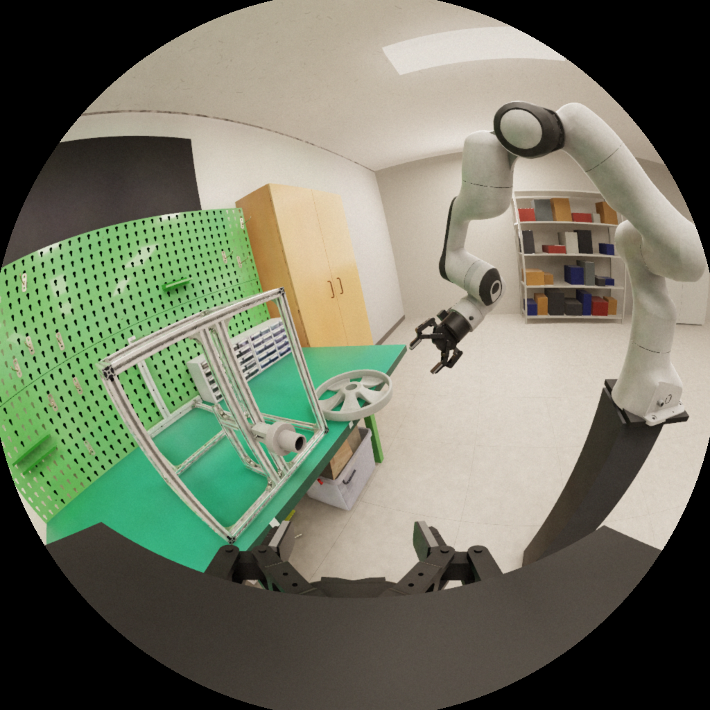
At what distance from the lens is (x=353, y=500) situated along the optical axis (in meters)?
1.304

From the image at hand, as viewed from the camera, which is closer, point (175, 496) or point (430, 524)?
point (175, 496)

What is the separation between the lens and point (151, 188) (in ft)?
2.710

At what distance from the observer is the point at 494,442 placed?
1.475 metres

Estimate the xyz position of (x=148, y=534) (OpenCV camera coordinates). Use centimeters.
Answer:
(-56.6, 49.0, 39.0)

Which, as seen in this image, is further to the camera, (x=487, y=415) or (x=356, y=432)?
(x=487, y=415)

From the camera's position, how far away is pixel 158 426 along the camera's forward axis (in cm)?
89.1

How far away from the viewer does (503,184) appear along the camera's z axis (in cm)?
33.8

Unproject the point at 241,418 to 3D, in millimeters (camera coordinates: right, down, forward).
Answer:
(-235, 131, 473)

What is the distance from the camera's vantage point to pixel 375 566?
91.1cm

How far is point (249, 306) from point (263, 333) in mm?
906

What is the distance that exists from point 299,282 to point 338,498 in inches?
54.49

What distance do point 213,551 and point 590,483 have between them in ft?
2.992

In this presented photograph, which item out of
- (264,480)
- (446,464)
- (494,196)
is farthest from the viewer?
(446,464)

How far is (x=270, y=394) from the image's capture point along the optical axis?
1053 mm

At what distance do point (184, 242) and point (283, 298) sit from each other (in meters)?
0.954

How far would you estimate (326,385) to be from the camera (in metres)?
0.971
